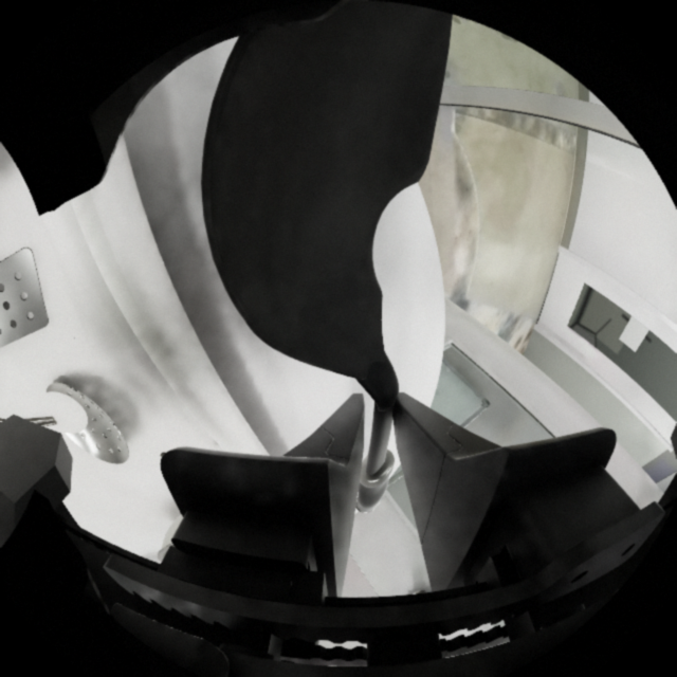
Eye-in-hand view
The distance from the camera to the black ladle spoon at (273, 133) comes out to 4 centimeters.
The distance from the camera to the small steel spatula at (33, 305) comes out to 6 centimeters.
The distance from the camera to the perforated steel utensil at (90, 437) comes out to 10 centimeters.
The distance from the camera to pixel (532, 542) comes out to 3 centimeters.
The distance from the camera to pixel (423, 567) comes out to 53 centimeters.
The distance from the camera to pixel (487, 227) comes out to 131 centimeters.
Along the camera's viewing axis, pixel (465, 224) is 122 centimeters out.
